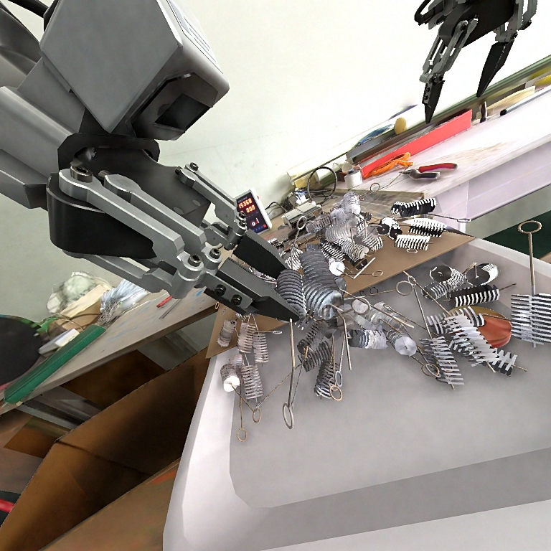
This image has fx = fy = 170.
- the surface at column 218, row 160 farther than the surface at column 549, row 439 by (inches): 25.8
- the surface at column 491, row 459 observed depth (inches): 4.8
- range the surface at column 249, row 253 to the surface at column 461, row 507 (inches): 7.9
